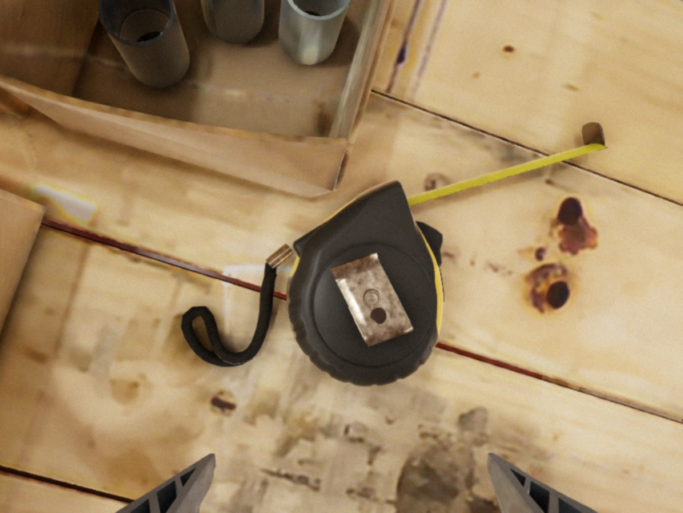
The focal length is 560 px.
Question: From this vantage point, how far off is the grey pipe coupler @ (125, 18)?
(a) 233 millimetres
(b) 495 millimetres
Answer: (a) 233 millimetres

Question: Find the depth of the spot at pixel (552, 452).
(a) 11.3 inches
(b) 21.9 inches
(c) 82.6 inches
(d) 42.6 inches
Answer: (a) 11.3 inches

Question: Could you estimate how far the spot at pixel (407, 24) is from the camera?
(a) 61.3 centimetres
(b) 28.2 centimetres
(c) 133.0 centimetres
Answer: (b) 28.2 centimetres

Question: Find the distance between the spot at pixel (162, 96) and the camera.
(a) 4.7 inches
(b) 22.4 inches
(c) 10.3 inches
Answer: (c) 10.3 inches

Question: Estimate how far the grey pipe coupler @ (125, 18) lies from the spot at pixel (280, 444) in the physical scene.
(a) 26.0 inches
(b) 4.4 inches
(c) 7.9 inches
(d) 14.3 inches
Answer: (c) 7.9 inches

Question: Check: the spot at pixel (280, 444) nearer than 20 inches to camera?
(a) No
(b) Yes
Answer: (b) Yes

